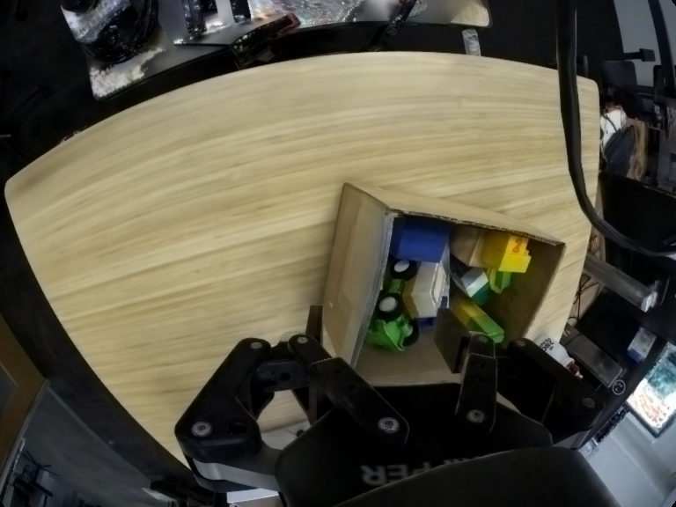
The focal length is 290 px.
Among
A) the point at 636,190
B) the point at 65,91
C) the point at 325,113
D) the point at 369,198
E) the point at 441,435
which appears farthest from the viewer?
the point at 65,91

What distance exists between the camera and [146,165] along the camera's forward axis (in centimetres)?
22.5

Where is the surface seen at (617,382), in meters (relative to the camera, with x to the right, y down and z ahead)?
(0.835, 0.385, 0.508)

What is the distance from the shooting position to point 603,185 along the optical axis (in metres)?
0.461

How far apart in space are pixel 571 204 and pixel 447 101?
1.027ft

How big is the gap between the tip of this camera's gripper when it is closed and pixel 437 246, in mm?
128

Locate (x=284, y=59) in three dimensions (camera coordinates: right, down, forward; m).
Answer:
(-0.214, -0.779, 0.965)

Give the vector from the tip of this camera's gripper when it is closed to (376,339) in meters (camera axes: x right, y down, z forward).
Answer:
(0.014, 0.048, 0.112)

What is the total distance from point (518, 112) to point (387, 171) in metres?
0.204

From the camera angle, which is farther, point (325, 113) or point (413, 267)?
point (413, 267)

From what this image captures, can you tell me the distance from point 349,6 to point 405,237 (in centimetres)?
34.6

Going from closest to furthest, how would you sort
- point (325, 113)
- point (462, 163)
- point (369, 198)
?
point (369, 198)
point (325, 113)
point (462, 163)

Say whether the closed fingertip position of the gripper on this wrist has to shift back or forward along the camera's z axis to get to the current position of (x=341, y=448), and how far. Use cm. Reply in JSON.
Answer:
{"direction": "back", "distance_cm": 10.4}

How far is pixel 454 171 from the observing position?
0.302m

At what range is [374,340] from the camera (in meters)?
0.283

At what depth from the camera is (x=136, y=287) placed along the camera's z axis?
0.268 meters

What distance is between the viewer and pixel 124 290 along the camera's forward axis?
0.265 metres

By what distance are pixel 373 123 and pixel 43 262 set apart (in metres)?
0.420

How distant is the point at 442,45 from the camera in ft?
3.471

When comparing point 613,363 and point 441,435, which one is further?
point 613,363

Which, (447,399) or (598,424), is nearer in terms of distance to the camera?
(447,399)

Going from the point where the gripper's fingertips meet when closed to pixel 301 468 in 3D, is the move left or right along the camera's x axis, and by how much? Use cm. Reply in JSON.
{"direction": "left", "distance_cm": 3.4}

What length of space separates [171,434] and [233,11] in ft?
2.144

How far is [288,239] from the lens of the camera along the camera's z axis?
0.952 feet

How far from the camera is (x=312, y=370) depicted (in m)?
0.091

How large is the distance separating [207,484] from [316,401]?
0.047 meters

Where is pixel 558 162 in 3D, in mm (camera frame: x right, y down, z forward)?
(337, -139, 335)
